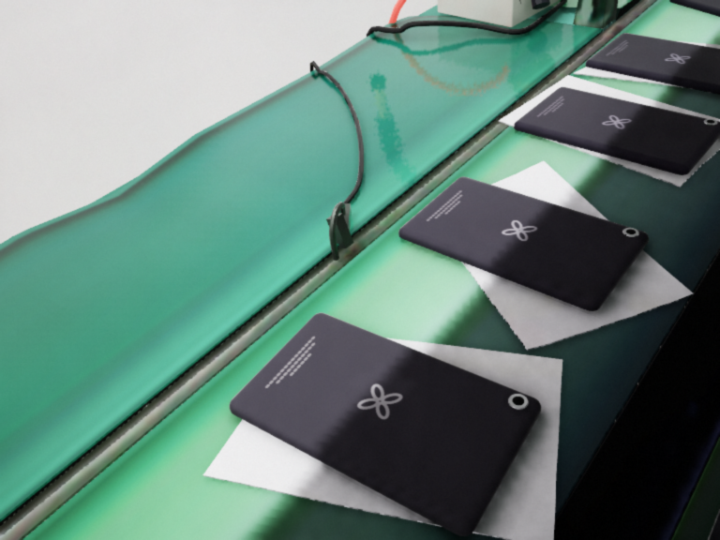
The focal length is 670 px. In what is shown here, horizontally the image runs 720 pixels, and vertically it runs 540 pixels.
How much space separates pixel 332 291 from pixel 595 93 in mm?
482

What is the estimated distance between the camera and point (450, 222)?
66.7 centimetres

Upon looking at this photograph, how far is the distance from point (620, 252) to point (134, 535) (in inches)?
18.07

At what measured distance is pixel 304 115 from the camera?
891 millimetres

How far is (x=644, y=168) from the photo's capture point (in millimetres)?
724

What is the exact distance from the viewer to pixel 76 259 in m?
0.689

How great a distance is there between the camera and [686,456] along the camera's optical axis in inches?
17.92

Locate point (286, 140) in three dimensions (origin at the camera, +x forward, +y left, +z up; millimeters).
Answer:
(843, 92, 163)

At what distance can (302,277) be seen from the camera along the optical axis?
643 millimetres

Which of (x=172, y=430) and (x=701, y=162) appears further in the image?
(x=701, y=162)

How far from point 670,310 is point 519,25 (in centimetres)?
65.1

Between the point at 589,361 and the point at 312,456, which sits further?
the point at 589,361

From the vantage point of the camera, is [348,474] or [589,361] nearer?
[348,474]

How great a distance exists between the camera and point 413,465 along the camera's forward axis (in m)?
0.456

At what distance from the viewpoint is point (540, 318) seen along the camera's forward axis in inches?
22.24

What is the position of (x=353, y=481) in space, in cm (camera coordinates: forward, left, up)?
(46.2, 0.4, -14.5)

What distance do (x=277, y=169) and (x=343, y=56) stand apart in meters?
0.331

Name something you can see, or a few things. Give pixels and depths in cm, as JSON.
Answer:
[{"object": "white sheet", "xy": [550, 322], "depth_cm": 56.0}, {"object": "small tablet", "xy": [673, 70], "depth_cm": 87.6}, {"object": "black cable", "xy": [313, 65], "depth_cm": 99.6}]
